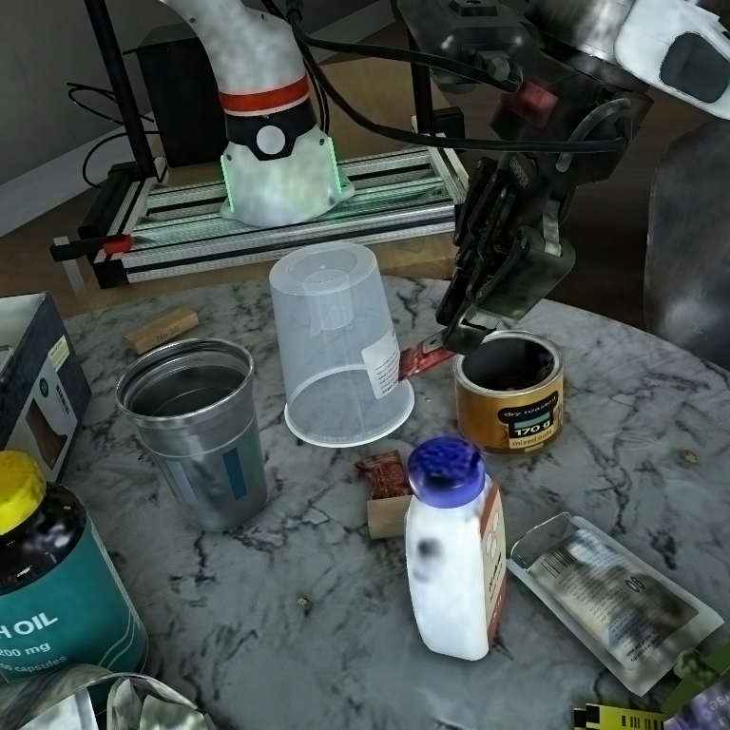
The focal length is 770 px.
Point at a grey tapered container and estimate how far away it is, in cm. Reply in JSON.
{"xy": [191, 432], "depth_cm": 50.0}
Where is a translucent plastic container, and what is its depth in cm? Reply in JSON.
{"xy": [326, 336], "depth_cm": 58.2}
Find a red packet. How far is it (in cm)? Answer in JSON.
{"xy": [430, 357], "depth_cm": 47.8}
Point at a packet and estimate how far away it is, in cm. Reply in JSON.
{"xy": [576, 580], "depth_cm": 46.3}
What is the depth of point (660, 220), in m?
1.035
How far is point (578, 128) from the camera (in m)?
0.357
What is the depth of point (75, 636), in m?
0.421
